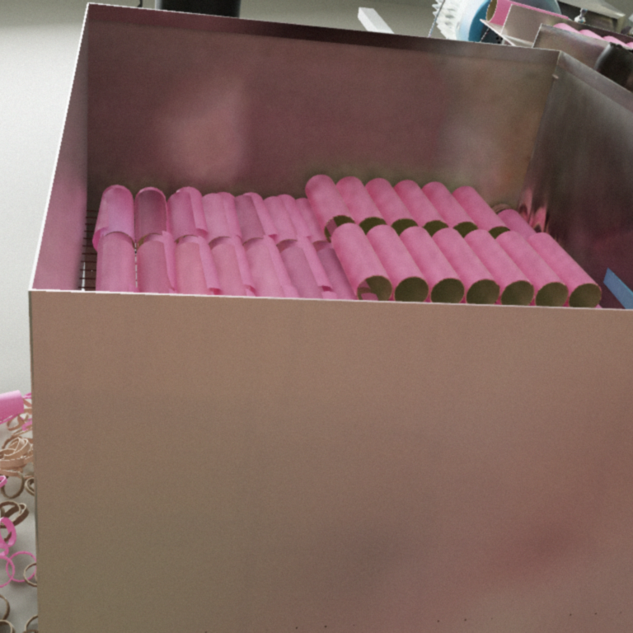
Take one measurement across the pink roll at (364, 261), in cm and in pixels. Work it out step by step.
Real span ≈ 5.3 cm
Edge pixels: (344, 272), (377, 256)
Span in the image = sqrt((377 - 344)^2 + (272 - 256)^2) = 37 px
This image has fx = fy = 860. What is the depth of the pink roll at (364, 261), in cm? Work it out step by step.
Depth = focal length * real span / span in the image = 860 * 5.3 / 37 = 123.2 cm
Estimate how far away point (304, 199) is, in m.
1.49
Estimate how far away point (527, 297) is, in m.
1.26
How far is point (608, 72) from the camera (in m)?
1.53
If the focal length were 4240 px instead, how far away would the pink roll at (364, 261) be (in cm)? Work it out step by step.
Depth = focal length * real span / span in the image = 4240 * 5.3 / 37 = 607.4 cm
